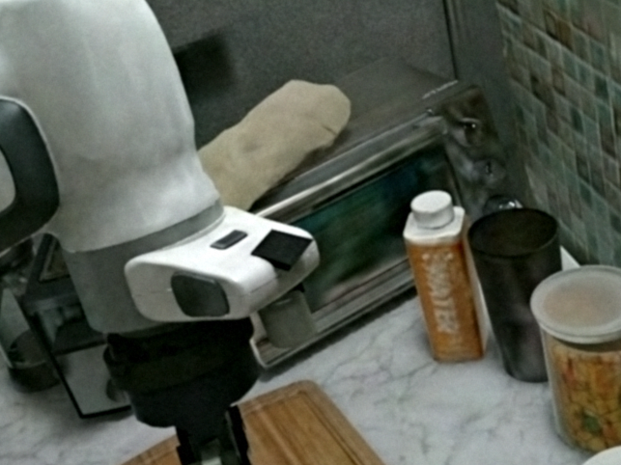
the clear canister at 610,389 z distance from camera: 86 centimetres.
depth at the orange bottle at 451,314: 104 centimetres.
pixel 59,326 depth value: 106 centimetres.
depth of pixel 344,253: 111 centimetres.
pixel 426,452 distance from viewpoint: 97 centimetres.
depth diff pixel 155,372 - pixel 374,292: -66 centimetres.
